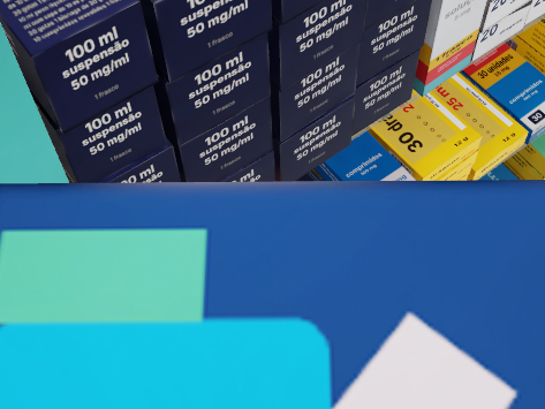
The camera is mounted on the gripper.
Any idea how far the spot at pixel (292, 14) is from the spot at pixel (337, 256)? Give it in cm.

I get 35.3 centimetres.

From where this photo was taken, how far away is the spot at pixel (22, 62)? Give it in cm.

Estimated at 36.7 centimetres.

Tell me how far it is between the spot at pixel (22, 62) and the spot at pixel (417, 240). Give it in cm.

Roughly 32.1 centimetres.

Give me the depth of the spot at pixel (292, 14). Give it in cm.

Around 41.5 centimetres.

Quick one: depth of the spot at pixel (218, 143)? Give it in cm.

That's 46.4 centimetres.

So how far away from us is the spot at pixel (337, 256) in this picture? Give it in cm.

About 7.6 centimetres from the camera.

